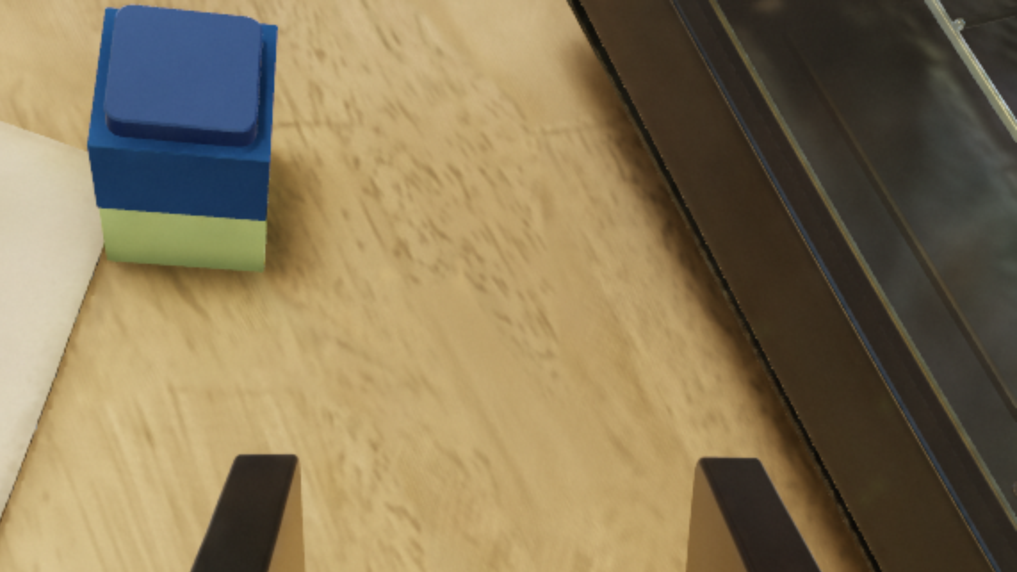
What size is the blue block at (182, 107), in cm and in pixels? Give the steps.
Physical size ≈ 3.7 cm
Opposite edges: (174, 213), (190, 11)
Apparent size = √((190 - 174)² + (213 - 11)²) = 203 px
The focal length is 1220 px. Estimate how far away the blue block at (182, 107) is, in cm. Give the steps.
Depth = focal length · physical size / apparent size = 1220 · 3.7 / 203 = 22.2 cm
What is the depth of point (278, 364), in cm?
24.7
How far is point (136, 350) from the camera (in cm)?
24.3
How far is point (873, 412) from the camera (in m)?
0.21
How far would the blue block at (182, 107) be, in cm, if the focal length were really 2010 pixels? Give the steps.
Depth = focal length · physical size / apparent size = 2010 · 3.7 / 203 = 36.6 cm
